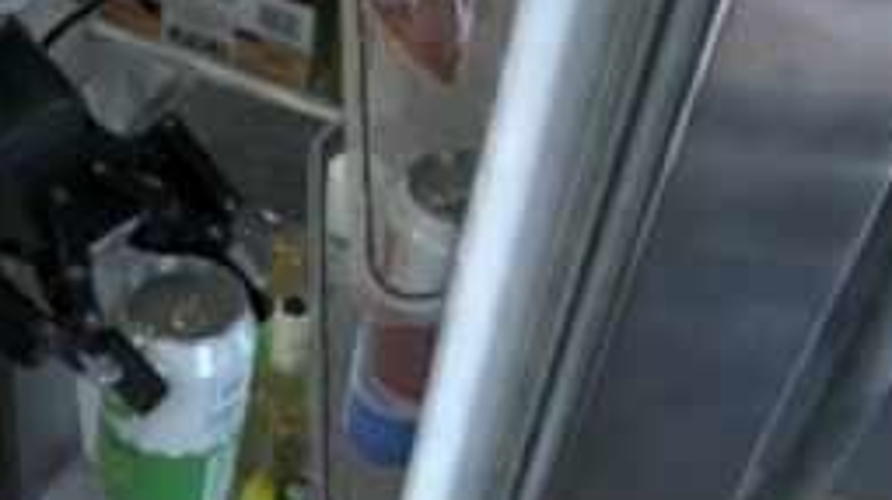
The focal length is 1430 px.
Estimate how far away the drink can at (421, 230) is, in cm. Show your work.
Actual span ≈ 6.9 cm
Opposite edges: (407, 293), (439, 151)
Span in pixels = √((439 - 407)² + (293 - 151)²) = 146 px
Depth = focal length × actual span / span in pixels = 1430 × 6.9 / 146 = 67.6 cm
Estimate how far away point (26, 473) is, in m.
1.748
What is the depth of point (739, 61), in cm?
51.6
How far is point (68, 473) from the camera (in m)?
1.846
